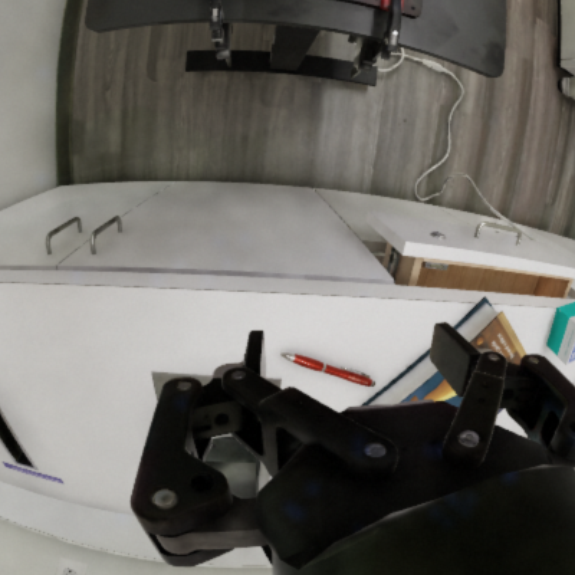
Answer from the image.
Euclidean distance the spot at x=190, y=283 to the red pen @ x=286, y=355	135 millimetres
closer to viewer the spot at x=384, y=92 vs the red pen @ x=286, y=355	The red pen @ x=286, y=355
the spot at x=171, y=440 distance from lens	78 millimetres
the spot at x=495, y=462 depth (from camera)	65 millimetres
depth reading for the spot at x=348, y=492	64 millimetres
distance camera to the spot at x=190, y=283	348 millimetres
measured depth of the spot at x=457, y=82	980 millimetres
